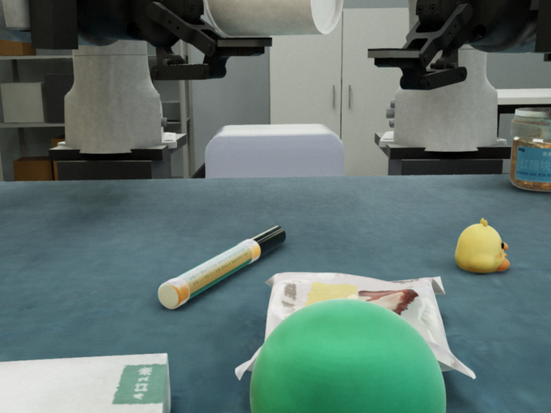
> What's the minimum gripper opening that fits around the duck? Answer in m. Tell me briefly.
Around 0.032 m across.
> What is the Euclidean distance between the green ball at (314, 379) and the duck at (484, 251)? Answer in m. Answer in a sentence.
It comes to 0.263 m.
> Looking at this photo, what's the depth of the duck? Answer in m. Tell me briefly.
Depth: 0.410 m.
